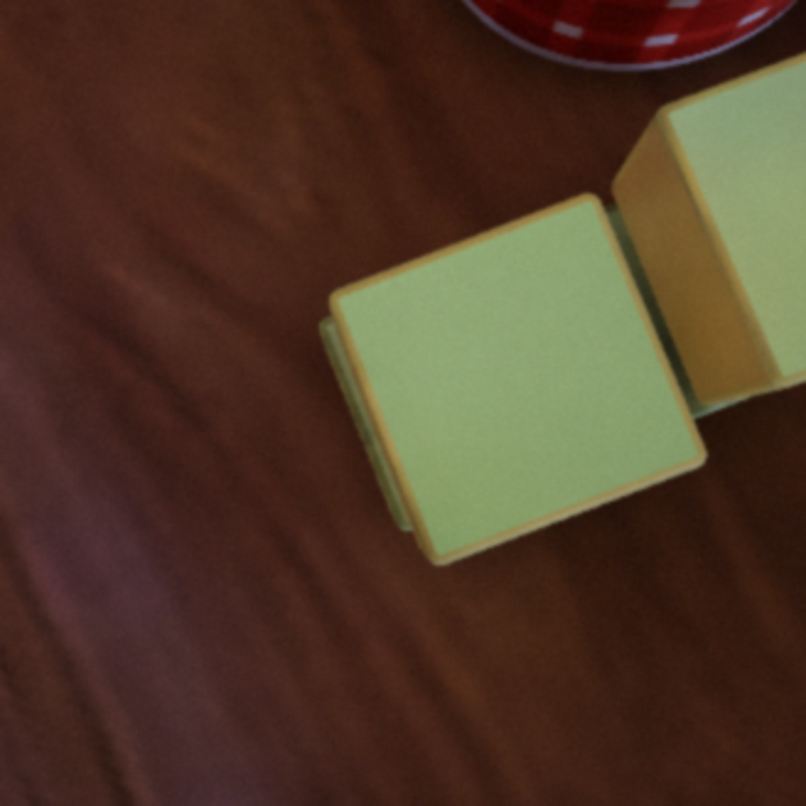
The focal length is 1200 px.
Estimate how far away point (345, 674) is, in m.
0.17
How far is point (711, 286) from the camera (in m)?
0.12
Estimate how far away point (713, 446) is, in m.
0.17
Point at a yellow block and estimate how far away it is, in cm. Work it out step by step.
Pixel: (578, 406)
Endpoints: (376, 432), (653, 325)
Size in pixels = √((653 − 376)² + (432 − 325)²) = 297 px
Physical size ≈ 2.9 cm
Depth = focal length × physical size / size in pixels = 1200 × 2.9 / 297 = 11.7 cm
